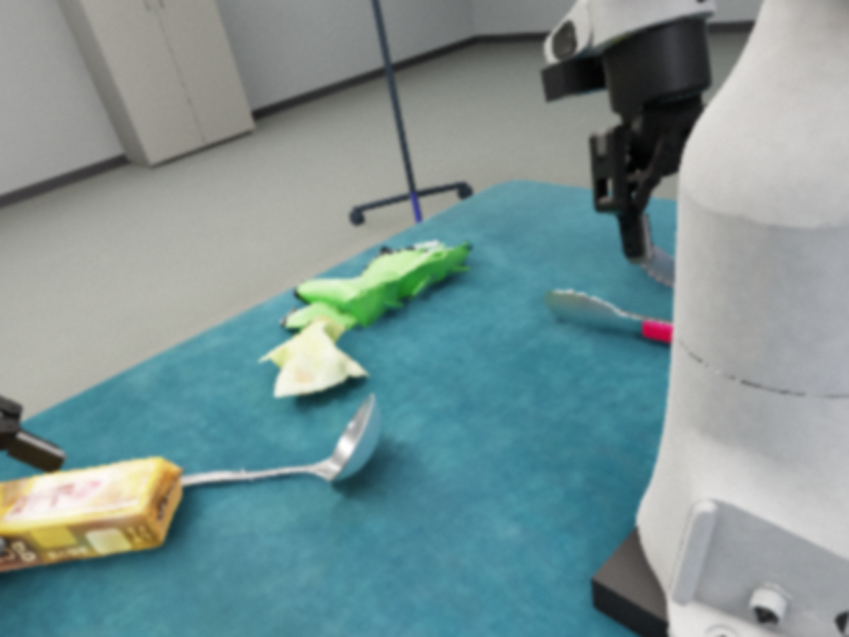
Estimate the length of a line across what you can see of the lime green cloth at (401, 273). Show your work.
Physical span ≈ 24.1 cm
Opposite edges: (280, 327), (472, 243)
Span in pixels = √((472 - 280)² + (327 - 243)²) = 210 px
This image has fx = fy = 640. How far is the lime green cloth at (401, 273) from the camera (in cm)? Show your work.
Distance = focal length · physical span / span in pixels = 640 · 24.1 / 210 = 73.4 cm
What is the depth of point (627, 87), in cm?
47.3
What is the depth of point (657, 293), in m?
0.640
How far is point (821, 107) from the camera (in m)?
0.208
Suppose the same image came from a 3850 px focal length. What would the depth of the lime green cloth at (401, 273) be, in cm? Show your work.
Distance = focal length · physical span / span in pixels = 3850 · 24.1 / 210 = 441.8 cm
